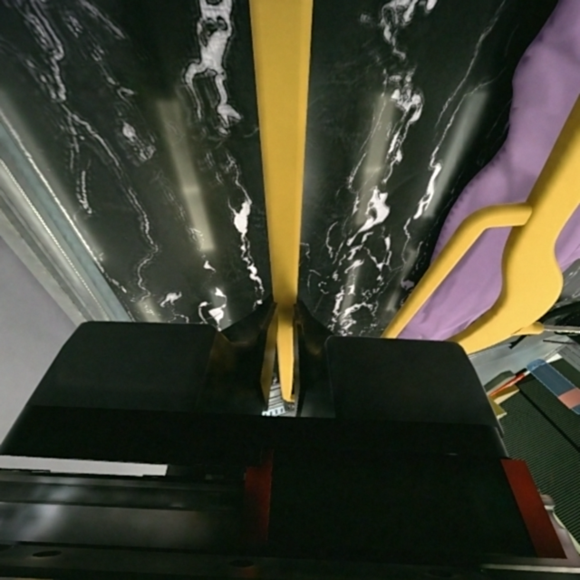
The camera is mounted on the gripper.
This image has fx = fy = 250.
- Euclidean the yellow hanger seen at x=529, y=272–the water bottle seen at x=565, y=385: 1106 millimeters
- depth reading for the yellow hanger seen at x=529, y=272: 99 millimeters
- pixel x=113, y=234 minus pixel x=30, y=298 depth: -35 millimeters
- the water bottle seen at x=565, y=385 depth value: 800 millimeters
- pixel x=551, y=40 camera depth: 143 millimeters
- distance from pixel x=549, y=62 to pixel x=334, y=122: 128 millimeters
